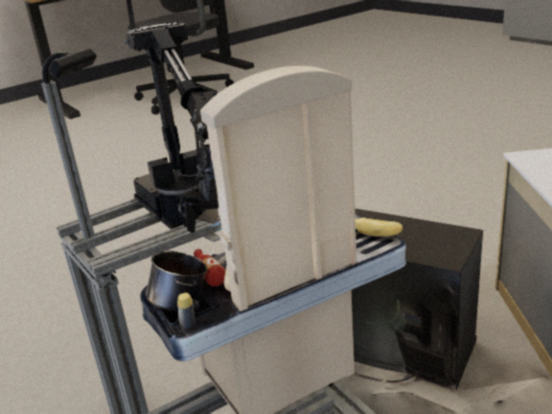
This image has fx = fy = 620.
Taking depth into account, what's the distance between the yellow banana at x=375, y=226 and the red ketchup bottle at x=211, y=274?
Options: 86.3 centimeters | 52.2 centimeters | 142.8 centimeters | 31.6 centimeters
Answer:
31.6 centimeters
quick q: the silver metal pot at x=168, y=294 under 70 centimeters from the cam?
Options: Yes | No
Answer:
No
Is the spot at pixel x=271, y=90 located more distant from the camera compared to the red ketchup bottle at x=211, y=274?
Options: No | Yes
Answer:
No
closer to camera: the spot at pixel x=539, y=313 or the spot at pixel x=88, y=313?
Options: the spot at pixel x=539, y=313 | the spot at pixel x=88, y=313
Answer:
the spot at pixel x=88, y=313
Is the spot at pixel x=497, y=289 nearer to the camera than the spot at pixel x=108, y=281, or the other way round?
Options: the spot at pixel x=497, y=289 | the spot at pixel x=108, y=281
Answer:
the spot at pixel x=108, y=281
Checking: how far is the yellow banana at x=375, y=226 from my camera right now?
Options: 112.9 centimeters | 246.4 centimeters
Answer:
112.9 centimeters
The spot at pixel x=271, y=90 and the silver metal pot at x=168, y=294: distance?
Options: 74.3 centimeters | 37.1 centimeters | 52.5 centimeters
Answer:
37.1 centimeters
how much farther is the spot at pixel x=126, y=349 compared to the spot at pixel x=205, y=147
Options: 28.2 centimeters | 245.5 centimeters | 119.4 centimeters | 58.1 centimeters
Answer:
28.2 centimeters
